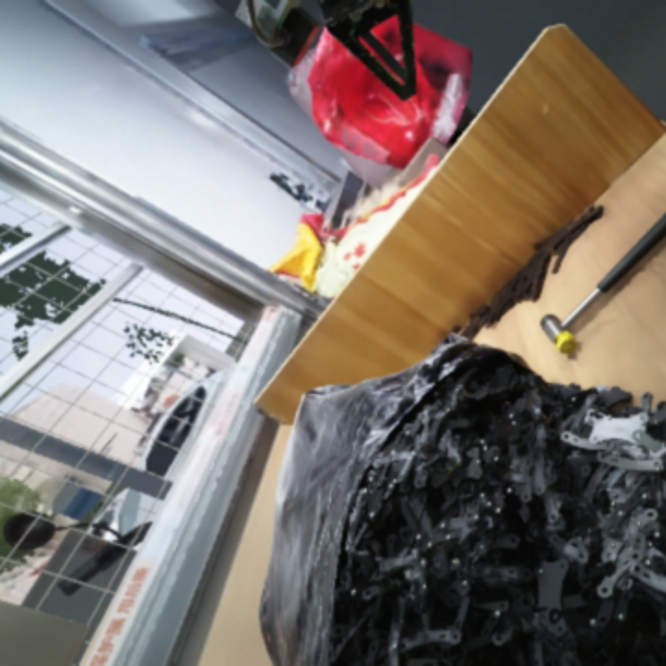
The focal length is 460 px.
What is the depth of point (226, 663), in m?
0.593
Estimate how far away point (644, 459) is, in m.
0.341
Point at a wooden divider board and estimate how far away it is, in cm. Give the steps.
Position in the image: (430, 291)
Edges: (272, 414), (612, 74)
Size in pixels = sqrt((612 - 272)**2 + (414 - 74)**2) = 481 px
True size ~ 78.2 cm
Distance from the camera = focal length * true size / size in pixels = 460 * 78.2 / 481 = 74.8 cm
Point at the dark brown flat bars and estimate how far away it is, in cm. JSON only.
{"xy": [585, 217], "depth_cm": 62.3}
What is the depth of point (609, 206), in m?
0.607
